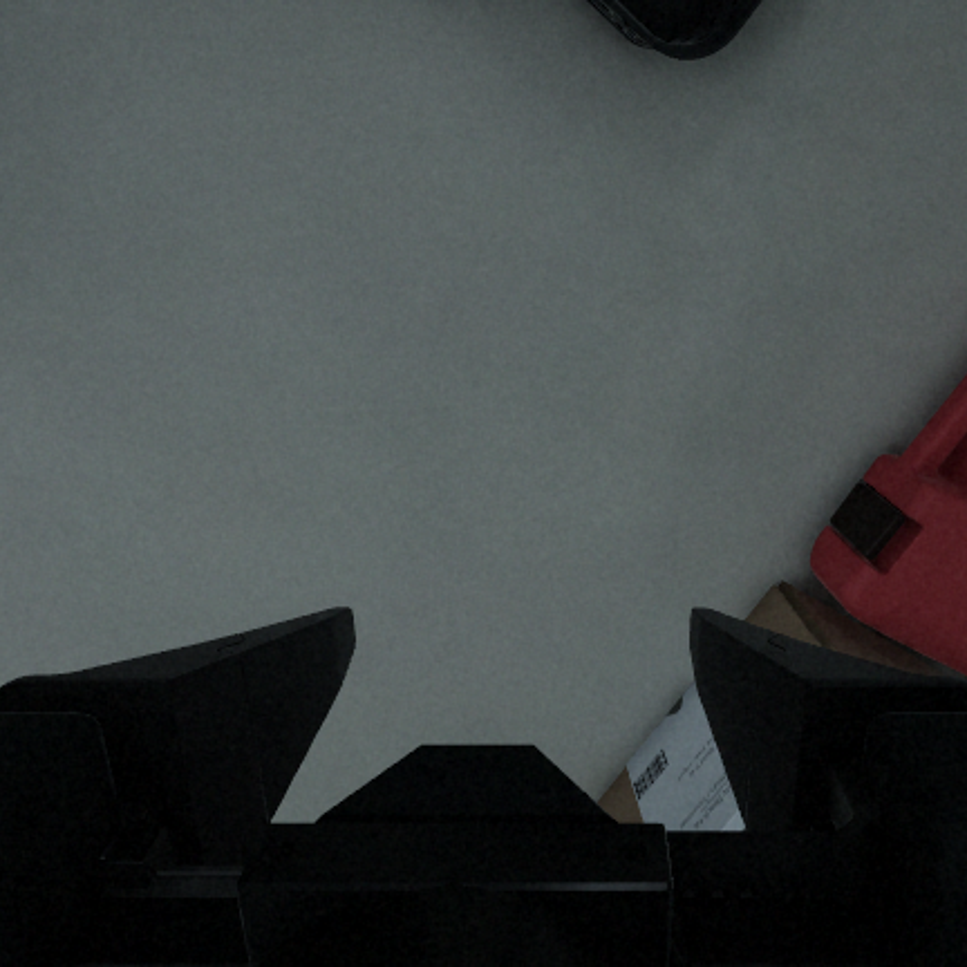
Along the gripper frame's vertical axis, how far is the surface at (612, 30) from where the gripper points?
Answer:
167 millimetres up.
Sideways move to line up with the surface at (612, 30), please.
Answer:
30 millimetres right.
Distance and direction, both horizontal and vertical, from the gripper's aim to the surface at (101, 656)?
Answer:
273 millimetres left and 172 millimetres down.
how far to the surface at (522, 41) from the fingertips
Answer:
~324 millimetres.
Approach-axis distance from fingertips to the surface at (612, 30), please.
Answer:
~288 millimetres.
